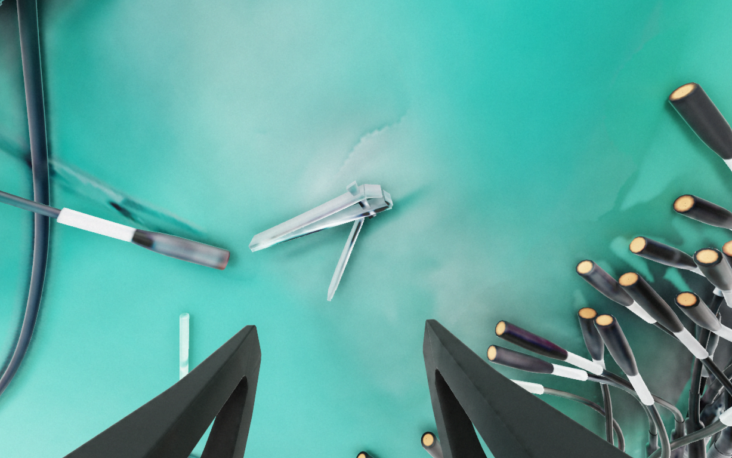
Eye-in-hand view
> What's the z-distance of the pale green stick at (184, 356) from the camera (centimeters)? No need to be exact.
~15 cm.
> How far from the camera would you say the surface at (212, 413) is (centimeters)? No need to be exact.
~7 cm.
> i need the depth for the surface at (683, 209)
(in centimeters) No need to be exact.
~13 cm.
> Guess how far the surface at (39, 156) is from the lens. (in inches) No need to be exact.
~4 in.
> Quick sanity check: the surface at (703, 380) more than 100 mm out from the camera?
Yes.
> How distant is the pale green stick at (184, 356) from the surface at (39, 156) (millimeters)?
~99 mm.
